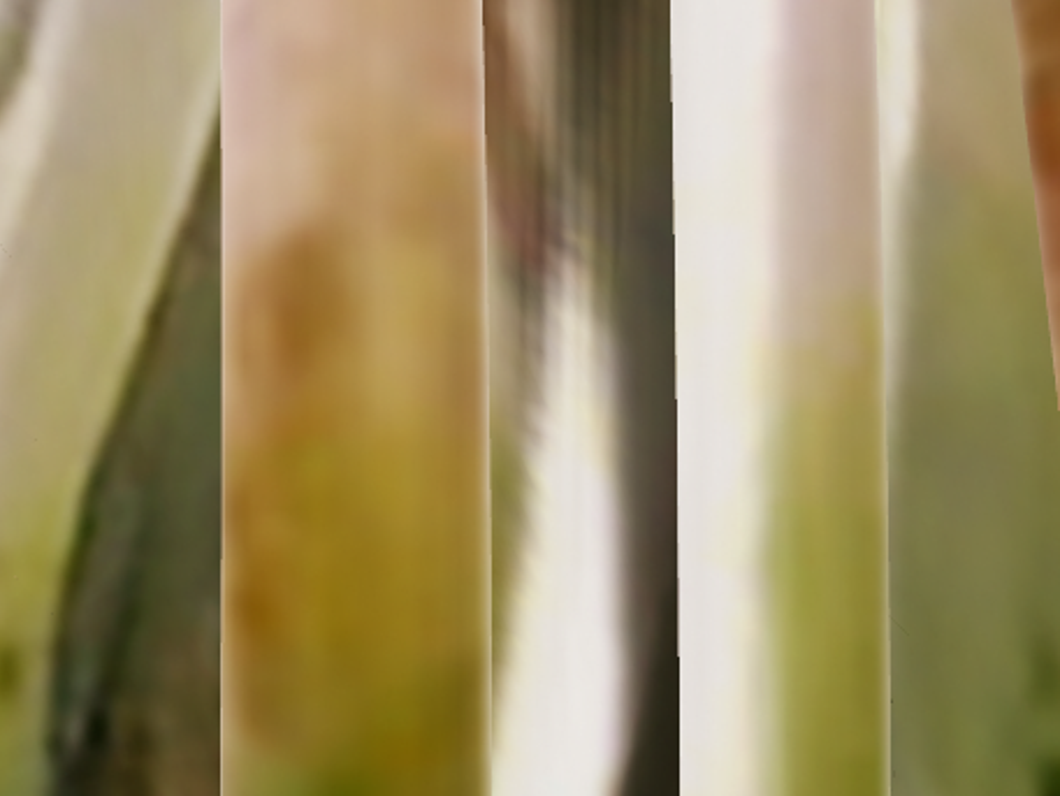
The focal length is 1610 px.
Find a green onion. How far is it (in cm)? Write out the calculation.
Position in the image: (381, 702)
Edge pixels: (222, 209), (486, 208)
Apparent size = √((486 − 222)² + (209 − 208)²) = 264 px
True size ≈ 1.8 cm
Depth = focal length × true size ÷ apparent size = 1610 × 1.8 ÷ 264 = 11.0 cm
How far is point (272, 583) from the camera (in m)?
0.10
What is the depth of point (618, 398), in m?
0.16
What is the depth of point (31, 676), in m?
0.18
